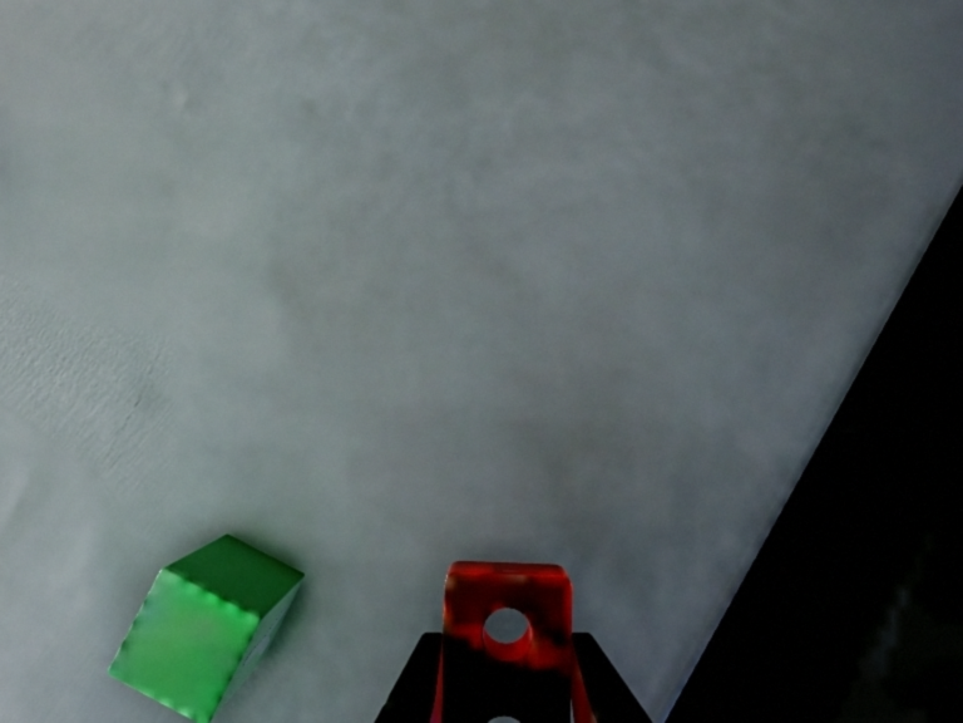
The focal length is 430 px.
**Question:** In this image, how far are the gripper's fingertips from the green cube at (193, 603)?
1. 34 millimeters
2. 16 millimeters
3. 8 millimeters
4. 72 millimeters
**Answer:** 4.

